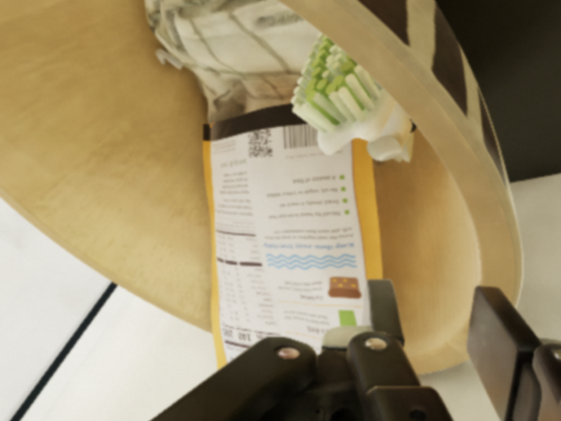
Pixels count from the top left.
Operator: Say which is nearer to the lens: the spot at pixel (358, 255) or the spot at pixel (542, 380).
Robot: The nearer one is the spot at pixel (542, 380).
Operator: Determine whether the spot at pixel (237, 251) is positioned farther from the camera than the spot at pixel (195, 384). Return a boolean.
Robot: False
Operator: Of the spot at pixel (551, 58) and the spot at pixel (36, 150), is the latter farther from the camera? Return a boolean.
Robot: True
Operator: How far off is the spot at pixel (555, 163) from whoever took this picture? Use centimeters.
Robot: That's 33.2 centimeters.
